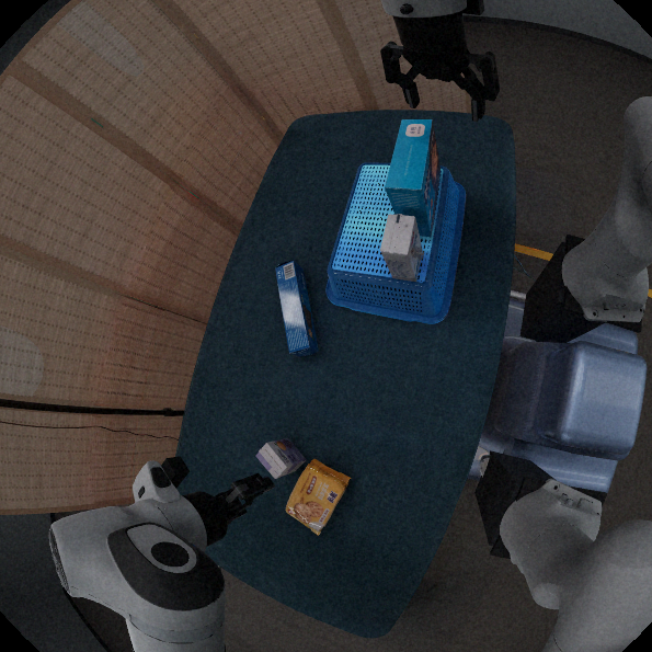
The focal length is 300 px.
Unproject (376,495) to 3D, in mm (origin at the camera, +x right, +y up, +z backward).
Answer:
(99, -335, -519)

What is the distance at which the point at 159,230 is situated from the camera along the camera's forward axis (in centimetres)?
106.8

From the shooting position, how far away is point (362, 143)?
731 mm

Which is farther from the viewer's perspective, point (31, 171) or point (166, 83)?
point (166, 83)

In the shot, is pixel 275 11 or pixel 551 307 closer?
pixel 551 307

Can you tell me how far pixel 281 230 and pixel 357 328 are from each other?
0.346m

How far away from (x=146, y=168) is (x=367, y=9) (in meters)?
1.031

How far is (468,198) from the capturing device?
58.1 cm

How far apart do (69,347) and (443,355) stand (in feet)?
4.036

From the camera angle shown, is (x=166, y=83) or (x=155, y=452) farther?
(x=155, y=452)

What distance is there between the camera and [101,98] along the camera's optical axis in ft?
1.965

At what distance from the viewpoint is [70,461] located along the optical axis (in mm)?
825

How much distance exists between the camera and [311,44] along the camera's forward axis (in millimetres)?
789

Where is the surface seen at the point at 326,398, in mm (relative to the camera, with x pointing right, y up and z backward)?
(0, -150, -607)

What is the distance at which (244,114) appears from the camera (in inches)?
43.73

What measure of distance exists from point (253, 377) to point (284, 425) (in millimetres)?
138

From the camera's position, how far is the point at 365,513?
518 mm
